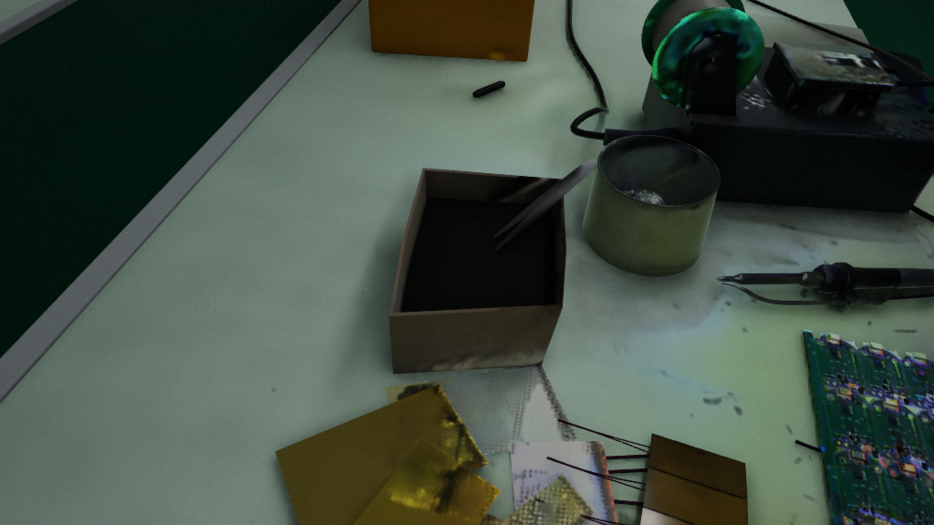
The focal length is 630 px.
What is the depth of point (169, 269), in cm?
43.1
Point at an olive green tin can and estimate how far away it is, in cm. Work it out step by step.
Position in the image: (669, 241)
Opposite edges: (590, 190), (709, 220)
Span in the image = √((709 - 590)² + (220 - 190)²) = 123 px
Physical span ≈ 8.4 cm
Depth = focal length × physical span / span in the image = 630 × 8.4 / 123 = 43.0 cm
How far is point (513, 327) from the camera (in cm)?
36.0
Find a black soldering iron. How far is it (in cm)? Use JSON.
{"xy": [849, 280], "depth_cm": 42.9}
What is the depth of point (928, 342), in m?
0.417
